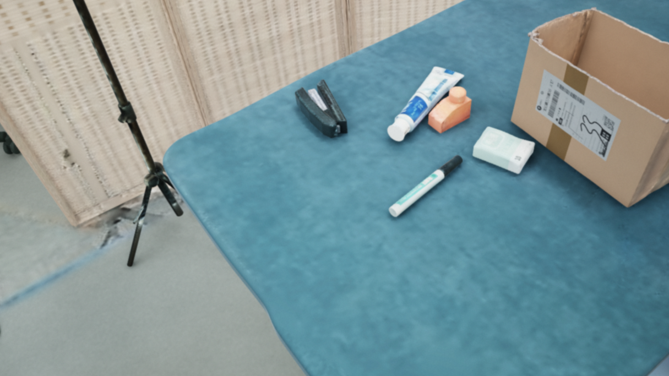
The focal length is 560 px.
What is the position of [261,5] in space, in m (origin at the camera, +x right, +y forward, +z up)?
(-0.210, 1.633, 0.526)

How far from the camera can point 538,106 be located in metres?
0.832

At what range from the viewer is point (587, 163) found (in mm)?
794

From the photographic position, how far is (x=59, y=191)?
1.689 meters

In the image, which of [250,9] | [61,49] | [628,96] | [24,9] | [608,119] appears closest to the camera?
[608,119]

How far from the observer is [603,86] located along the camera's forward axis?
708 mm

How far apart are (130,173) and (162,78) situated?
341 millimetres

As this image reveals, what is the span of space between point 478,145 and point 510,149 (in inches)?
1.82

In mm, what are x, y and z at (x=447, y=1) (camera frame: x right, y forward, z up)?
(383, 1905, 630)

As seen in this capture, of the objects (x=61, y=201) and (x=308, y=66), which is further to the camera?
(x=308, y=66)

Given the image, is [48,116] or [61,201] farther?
[61,201]

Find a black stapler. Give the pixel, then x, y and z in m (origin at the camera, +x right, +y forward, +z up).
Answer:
(308,104), at (-0.042, 0.928, 0.137)

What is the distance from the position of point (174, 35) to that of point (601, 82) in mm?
1182

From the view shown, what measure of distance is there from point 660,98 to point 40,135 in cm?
147.0

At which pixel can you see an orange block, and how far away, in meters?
[442,120], 0.882 meters

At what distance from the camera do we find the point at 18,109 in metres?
1.474

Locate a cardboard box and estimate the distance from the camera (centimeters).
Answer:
(608, 67), 84.7 centimeters

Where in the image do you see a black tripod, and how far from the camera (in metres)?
[84, 15], 1.191 metres

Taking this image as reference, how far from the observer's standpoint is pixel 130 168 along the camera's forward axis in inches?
69.46

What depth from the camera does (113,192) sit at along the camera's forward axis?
1.788 m

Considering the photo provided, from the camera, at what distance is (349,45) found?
1851 millimetres
